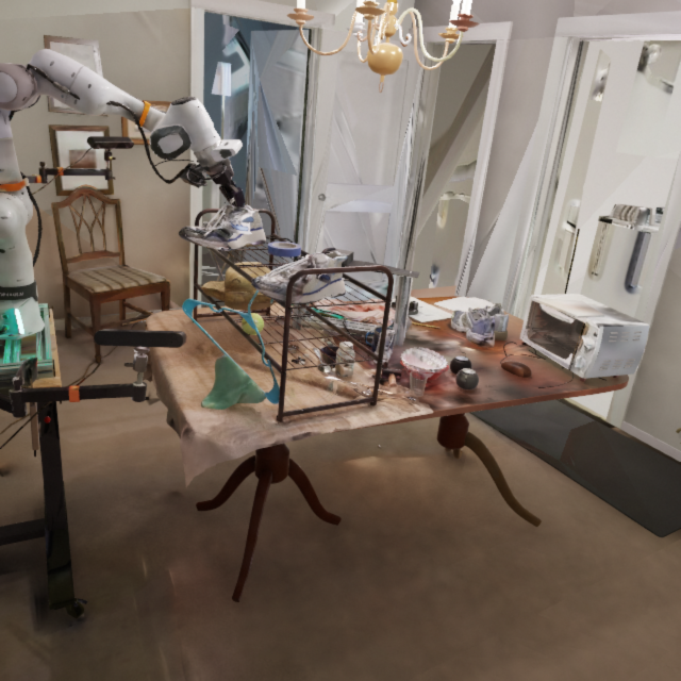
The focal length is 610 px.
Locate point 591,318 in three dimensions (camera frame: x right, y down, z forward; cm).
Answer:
(82.3, -7.2, 199.9)

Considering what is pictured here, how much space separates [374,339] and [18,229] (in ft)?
3.613

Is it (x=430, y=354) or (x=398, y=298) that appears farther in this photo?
(x=398, y=298)

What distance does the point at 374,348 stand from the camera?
206.2 cm

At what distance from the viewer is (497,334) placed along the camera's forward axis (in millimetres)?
2296

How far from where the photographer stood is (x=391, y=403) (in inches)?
67.63

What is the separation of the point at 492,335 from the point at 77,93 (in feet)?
4.985

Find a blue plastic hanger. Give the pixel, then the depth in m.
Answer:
[189, 305], 1.705 m

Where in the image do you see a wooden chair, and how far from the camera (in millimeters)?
[106, 281], 3475 millimeters

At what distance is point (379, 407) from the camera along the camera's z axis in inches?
66.94

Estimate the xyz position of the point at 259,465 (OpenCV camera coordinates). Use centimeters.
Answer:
(-28.3, 43.5, 211.8)

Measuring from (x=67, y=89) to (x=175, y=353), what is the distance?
2.623ft

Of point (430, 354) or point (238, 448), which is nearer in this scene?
point (238, 448)

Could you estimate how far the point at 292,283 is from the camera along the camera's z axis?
144.0 cm

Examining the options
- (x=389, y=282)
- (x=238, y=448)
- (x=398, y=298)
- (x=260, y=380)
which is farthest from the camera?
(x=398, y=298)

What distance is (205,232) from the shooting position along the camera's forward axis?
5.511 ft

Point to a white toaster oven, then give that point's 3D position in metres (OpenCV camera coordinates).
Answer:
[561,334], at (0.755, -0.020, 2.082)

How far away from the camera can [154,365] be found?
192.9cm

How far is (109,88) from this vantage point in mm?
1582

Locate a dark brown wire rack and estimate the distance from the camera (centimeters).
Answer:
(282,395), 154.6 centimeters

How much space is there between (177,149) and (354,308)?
104.9 centimetres
